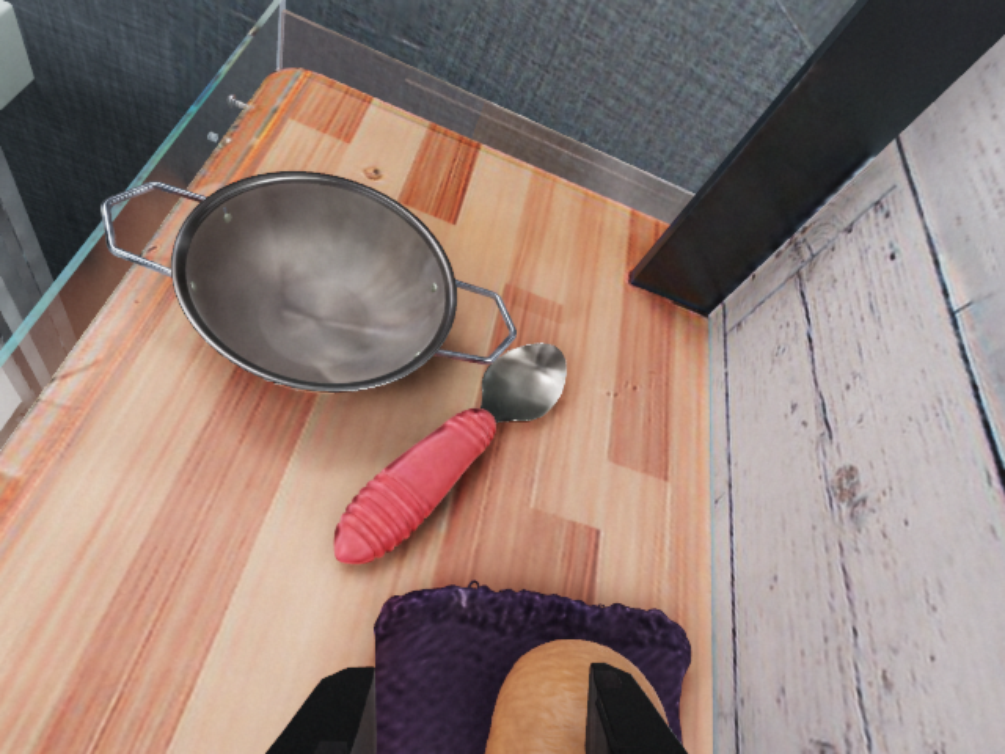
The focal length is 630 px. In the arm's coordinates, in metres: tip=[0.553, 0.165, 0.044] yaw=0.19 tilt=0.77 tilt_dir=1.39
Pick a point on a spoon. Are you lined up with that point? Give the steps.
Spoon: pixel (504, 391)
Spot straight below the gripper: (436, 719)
Error right in the picture ≈ 0.024 m
Error up in the picture ≈ 0.122 m
Picture right, in the arm's axes = (cos(yaw), sin(yaw)) = (cos(0.19), sin(0.19)) = (0.982, 0.189)
Picture up, in the arm's axes = (-sin(yaw), cos(yaw)) = (-0.189, 0.982)
Move = error right × picture right + error up × picture up = 0.024 × (0.982, 0.189) + 0.122 × (-0.189, 0.982) = (0.001, 0.124) m
Goal = tip + move = (0.553, 0.165) + (0.001, 0.124) = (0.554, 0.289) m
Distance to move = √(0.001² + 0.124²) = 0.124 m
Lined up (within 0.02 m)? 0.124 ≥ 0.02, so no
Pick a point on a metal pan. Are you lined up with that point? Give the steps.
Metal pan: pixel (280, 303)
Spot straight below the gripper: (436, 719)
Error right in the picture ≈ -0.070 m
Error up in the picture ≈ 0.145 m
Picture right, in the arm's axes = (cos(yaw), sin(yaw)) = (cos(0.19), sin(0.19)) = (0.982, 0.189)
Picture up, in the arm's axes = (-sin(yaw), cos(yaw)) = (-0.189, 0.982)
Move = error right × picture right + error up × picture up = -0.070 × (0.982, 0.189) + 0.145 × (-0.189, 0.982) = (-0.096, 0.129) m
Goal = tip + move = (0.553, 0.165) + (-0.096, 0.129) = (0.457, 0.294) m
Distance to move = √((-0.096)² + 0.129²) = 0.161 m
Lined up (within 0.02 m)? 0.161 ≥ 0.02, so no
